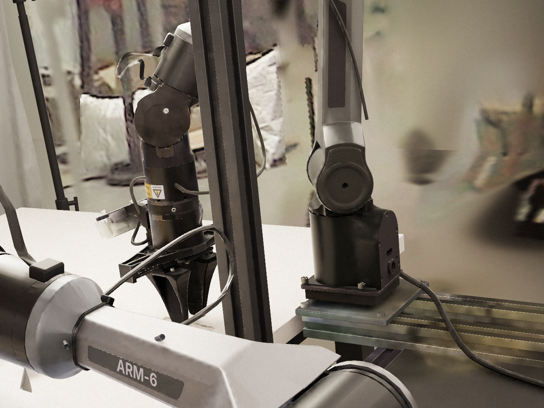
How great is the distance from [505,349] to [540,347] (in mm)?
40

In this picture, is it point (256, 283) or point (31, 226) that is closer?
point (256, 283)

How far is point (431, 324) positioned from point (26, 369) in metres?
0.433

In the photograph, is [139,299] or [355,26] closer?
[355,26]

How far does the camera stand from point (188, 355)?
1.674ft

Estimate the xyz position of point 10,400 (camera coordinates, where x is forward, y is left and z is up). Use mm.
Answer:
(619, 154, -116)

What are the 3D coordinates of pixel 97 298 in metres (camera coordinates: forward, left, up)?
(0.564, 0.094, -0.051)

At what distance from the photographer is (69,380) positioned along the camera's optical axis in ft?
3.492

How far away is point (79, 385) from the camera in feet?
3.445

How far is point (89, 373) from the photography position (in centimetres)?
107.7

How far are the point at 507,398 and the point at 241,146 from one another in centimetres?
36.2

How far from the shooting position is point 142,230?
159.4cm

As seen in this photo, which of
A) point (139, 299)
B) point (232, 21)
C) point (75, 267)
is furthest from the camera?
point (75, 267)

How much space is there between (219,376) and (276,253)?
92.8 cm

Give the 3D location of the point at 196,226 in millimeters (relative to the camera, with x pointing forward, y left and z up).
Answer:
(1141, 82, -24)

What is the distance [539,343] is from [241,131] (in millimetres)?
399

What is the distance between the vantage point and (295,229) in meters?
1.528

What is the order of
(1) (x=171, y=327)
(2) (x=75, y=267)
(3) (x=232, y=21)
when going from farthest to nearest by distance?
(2) (x=75, y=267), (3) (x=232, y=21), (1) (x=171, y=327)

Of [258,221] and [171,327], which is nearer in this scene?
[171,327]

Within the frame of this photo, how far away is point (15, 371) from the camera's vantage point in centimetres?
65.5

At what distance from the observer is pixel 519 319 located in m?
1.129

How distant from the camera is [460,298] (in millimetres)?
1180
